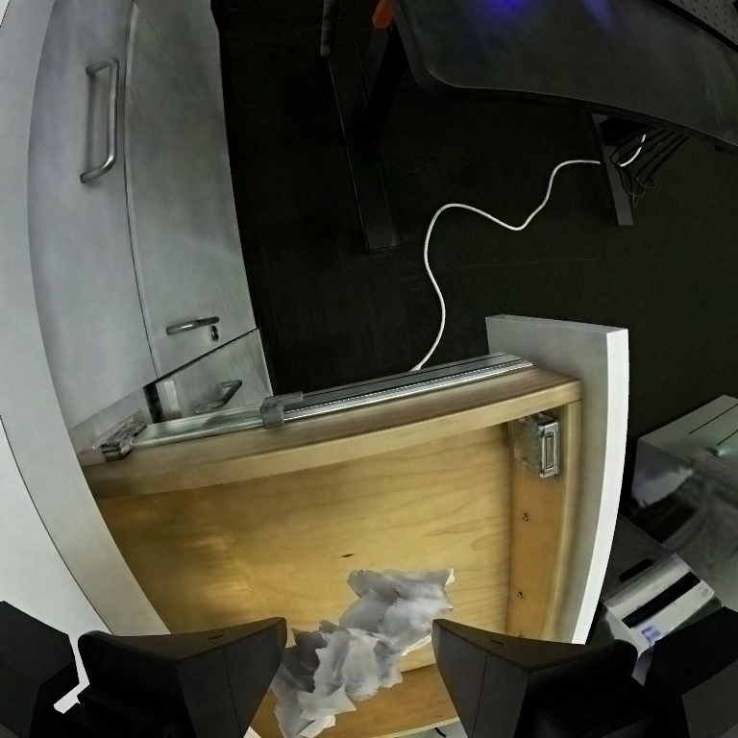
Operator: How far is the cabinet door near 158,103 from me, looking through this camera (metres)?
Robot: approx. 0.31 metres
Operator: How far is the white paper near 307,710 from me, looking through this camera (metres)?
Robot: approx. 0.08 metres
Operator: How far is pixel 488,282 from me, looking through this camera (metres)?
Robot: approx. 0.98 metres
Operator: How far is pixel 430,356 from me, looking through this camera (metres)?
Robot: approx. 0.99 metres
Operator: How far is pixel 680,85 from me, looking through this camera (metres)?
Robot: approx. 0.17 metres
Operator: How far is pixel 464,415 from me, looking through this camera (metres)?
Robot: approx. 0.19 metres
